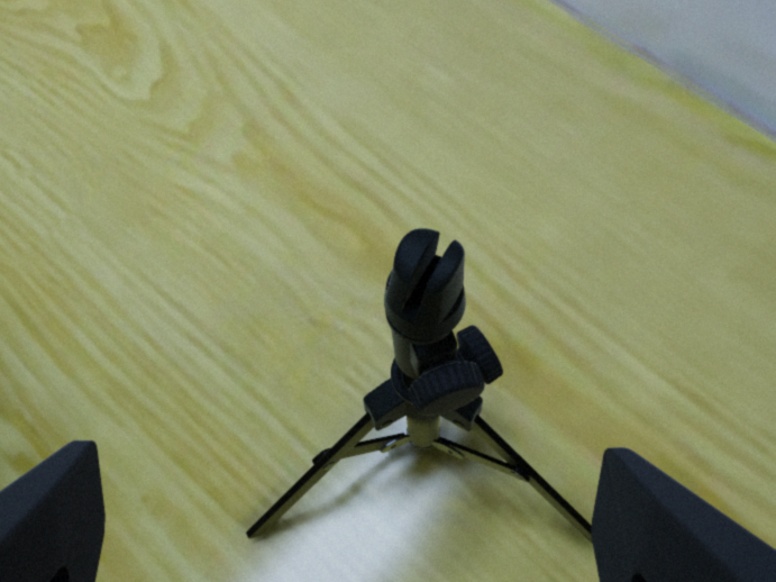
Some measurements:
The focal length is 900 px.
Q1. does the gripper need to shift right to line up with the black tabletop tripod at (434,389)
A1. Yes.

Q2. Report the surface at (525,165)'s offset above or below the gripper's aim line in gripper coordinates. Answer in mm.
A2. Down 104mm.

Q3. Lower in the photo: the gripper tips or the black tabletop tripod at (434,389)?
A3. The gripper tips.

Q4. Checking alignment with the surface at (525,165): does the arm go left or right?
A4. Right.

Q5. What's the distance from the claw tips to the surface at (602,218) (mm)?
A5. About 370mm.

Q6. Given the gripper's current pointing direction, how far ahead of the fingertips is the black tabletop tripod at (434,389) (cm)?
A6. About 13.0cm.

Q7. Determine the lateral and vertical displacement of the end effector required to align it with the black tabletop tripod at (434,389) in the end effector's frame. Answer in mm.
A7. Right 26mm / down 82mm.

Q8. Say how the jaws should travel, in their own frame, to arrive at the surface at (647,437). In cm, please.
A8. Right 13.6cm / down 18.7cm / forward 23.6cm.

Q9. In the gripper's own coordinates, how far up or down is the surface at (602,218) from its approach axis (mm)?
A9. Down 121mm.

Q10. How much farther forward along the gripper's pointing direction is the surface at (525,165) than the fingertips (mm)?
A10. About 353mm.

